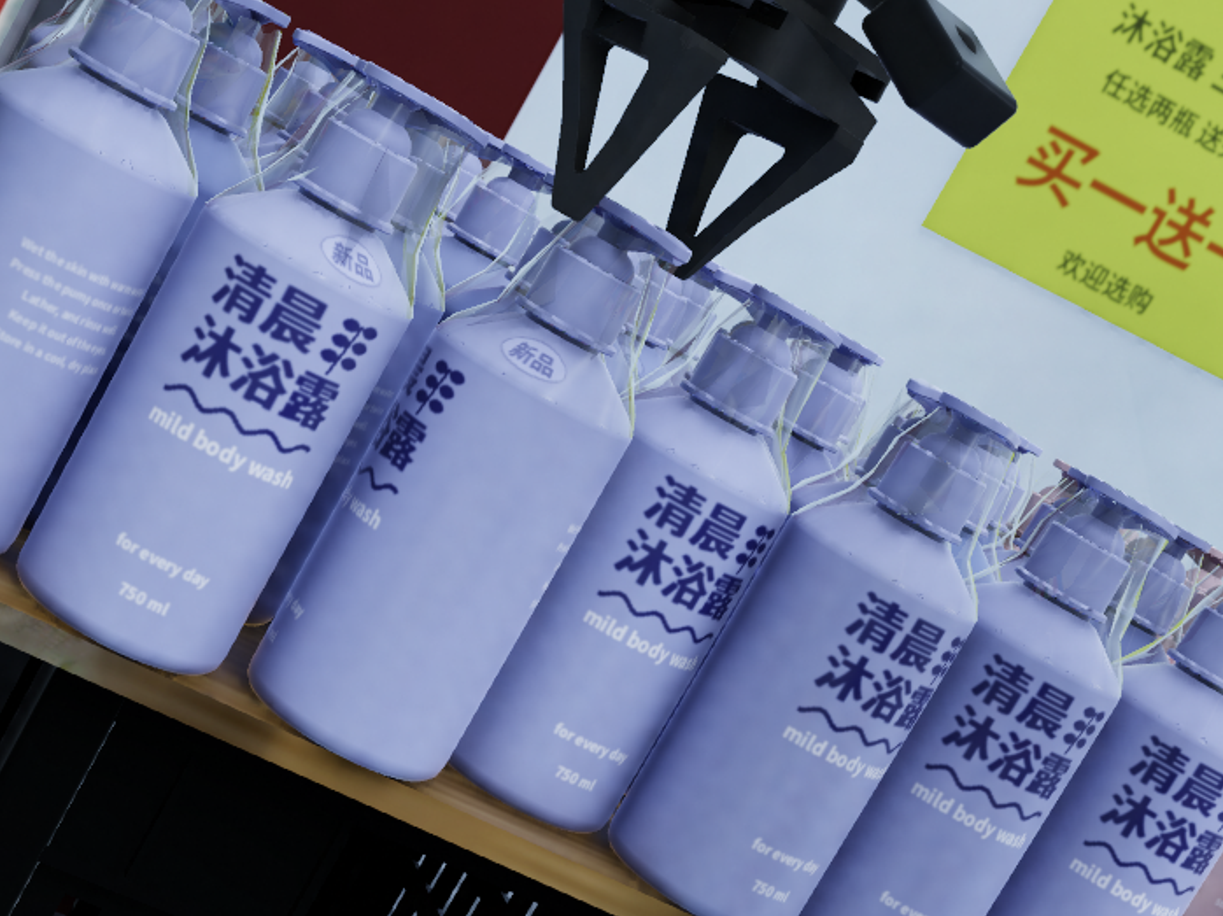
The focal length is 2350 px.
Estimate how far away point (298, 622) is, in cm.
83.1
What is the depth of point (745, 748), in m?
0.87
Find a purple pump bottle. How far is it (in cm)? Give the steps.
Location: (507, 472)
Edges: (325, 747), (632, 210)
Size in the image = √((632 − 325)² + (747 − 210)²) = 619 px
Actual size ≈ 21.7 cm
Distance from the camera = focal length × actual size / size in the image = 2350 × 21.7 / 619 = 82.4 cm
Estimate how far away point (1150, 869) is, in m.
0.93
